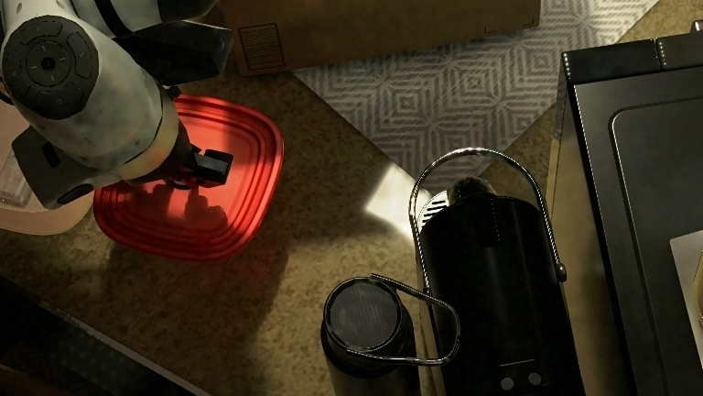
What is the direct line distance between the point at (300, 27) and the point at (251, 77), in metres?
0.10 metres.

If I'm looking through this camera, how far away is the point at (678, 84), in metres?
1.16 metres.

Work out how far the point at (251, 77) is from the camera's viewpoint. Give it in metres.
1.53 metres.

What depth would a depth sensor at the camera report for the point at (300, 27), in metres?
1.45 metres.

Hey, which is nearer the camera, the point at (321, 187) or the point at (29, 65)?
The point at (29, 65).

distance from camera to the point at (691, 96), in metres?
1.15 metres.

